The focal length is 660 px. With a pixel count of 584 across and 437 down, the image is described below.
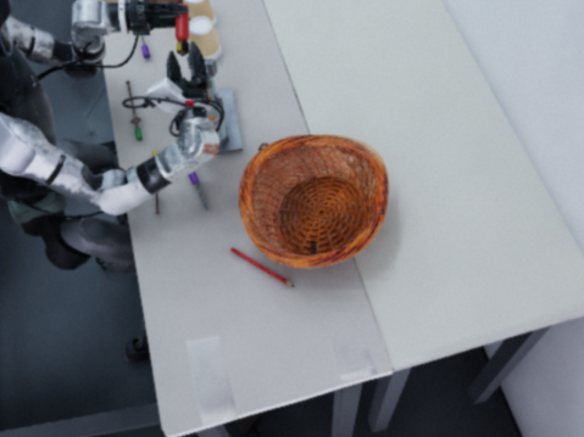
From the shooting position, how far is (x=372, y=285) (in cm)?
119.0

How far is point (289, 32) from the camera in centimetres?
150.1

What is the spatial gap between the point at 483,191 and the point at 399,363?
0.384 meters

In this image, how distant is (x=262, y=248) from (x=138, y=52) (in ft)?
2.045

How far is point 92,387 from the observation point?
1.899 meters

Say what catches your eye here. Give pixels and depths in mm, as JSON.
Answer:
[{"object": "orange wicker basket", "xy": [309, 235], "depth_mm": 1225}]

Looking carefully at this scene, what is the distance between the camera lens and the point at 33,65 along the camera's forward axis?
2521 mm

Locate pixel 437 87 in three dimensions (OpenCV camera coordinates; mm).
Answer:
(308, -281, 1407)

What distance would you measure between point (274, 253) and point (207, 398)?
267 mm

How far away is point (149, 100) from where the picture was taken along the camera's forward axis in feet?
3.671

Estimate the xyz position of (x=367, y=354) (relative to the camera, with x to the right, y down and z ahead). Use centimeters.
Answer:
(12.8, 23.2, 112.9)

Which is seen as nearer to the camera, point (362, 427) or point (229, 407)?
point (229, 407)

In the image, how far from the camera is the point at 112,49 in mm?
1497

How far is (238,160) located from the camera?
4.377ft

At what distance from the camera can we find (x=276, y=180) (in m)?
1.267

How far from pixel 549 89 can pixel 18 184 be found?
993mm
